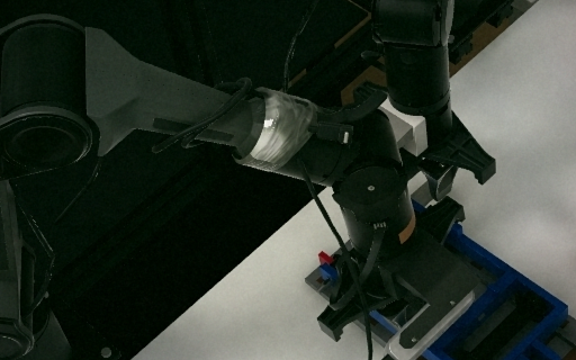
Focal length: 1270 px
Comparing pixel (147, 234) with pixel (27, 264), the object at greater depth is pixel (147, 234).
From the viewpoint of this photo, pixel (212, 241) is 1.73 metres away.
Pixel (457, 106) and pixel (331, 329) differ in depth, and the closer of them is pixel (331, 329).
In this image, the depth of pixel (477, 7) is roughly 1.41 metres.
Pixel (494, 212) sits 1.30 metres from the camera.
